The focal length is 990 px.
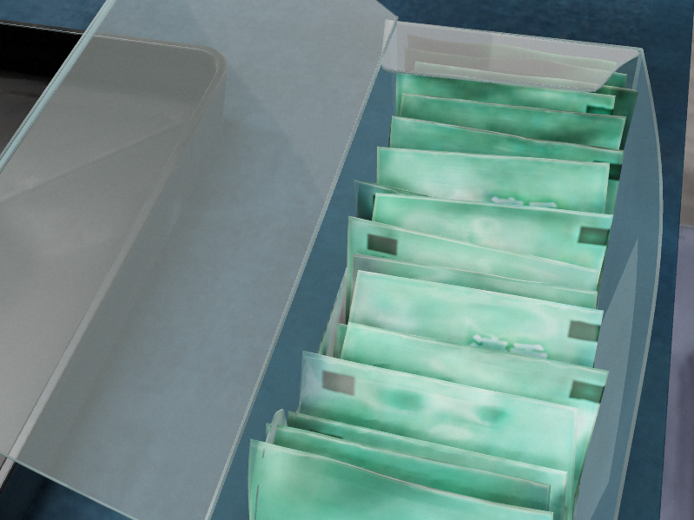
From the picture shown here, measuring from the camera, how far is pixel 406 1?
0.575 meters

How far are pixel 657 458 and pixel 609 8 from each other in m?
0.292

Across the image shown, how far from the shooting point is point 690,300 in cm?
85.7

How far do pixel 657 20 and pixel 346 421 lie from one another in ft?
1.126

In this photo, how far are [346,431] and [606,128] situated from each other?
154 millimetres

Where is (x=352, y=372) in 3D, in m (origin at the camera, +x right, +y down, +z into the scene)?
(0.002, 0.037, 0.321)

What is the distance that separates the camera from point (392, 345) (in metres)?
0.327

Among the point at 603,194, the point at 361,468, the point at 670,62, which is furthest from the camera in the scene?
the point at 670,62

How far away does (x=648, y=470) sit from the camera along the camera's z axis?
14.36 inches

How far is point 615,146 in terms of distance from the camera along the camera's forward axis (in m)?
0.374

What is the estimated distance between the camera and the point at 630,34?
21.57 inches

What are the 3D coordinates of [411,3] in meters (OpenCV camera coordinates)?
(0.037, -0.148, 0.574)

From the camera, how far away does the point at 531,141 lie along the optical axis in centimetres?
36.2

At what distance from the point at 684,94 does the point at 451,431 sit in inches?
10.90

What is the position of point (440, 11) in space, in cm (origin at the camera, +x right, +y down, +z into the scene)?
(5.3, -14.1, 56.7)

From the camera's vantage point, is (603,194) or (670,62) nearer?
(603,194)

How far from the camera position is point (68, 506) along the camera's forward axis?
35.5 centimetres

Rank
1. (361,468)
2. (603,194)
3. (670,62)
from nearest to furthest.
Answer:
(361,468)
(603,194)
(670,62)

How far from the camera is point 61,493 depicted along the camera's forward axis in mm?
359

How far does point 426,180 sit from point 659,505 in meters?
0.142

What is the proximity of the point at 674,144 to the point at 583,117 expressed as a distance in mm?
134
